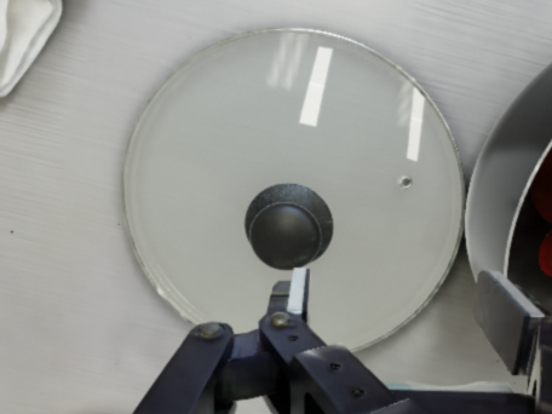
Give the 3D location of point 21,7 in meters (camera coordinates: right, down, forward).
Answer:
(-0.160, -0.126, 0.289)

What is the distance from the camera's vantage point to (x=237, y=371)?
0.108m

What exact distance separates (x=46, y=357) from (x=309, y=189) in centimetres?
29.0

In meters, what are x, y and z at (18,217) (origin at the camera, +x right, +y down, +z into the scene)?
(-0.198, 0.009, 0.345)

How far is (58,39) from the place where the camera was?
30.0cm

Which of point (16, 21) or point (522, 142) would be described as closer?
point (522, 142)

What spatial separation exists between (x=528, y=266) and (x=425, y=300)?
8.2 centimetres

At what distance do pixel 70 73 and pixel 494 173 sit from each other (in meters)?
0.283

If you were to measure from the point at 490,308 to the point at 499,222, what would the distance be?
0.077 metres

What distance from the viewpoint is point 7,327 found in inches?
14.92

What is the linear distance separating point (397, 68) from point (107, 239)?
0.250 metres

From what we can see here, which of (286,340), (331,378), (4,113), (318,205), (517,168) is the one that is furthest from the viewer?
(4,113)

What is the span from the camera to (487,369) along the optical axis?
12.82 inches

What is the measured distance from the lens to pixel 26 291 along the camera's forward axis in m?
0.365

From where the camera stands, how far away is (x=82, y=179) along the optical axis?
32.8cm

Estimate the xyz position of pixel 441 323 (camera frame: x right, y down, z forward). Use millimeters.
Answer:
(135, 95, 320)

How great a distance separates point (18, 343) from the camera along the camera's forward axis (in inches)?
15.06

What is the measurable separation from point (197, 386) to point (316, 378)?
0.087ft

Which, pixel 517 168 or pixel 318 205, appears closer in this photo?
pixel 517 168

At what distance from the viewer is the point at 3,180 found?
1.107 ft

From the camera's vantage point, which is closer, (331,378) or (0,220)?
(331,378)

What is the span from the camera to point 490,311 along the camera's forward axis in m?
0.138

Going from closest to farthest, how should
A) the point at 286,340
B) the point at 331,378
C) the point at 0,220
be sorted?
the point at 331,378 → the point at 286,340 → the point at 0,220
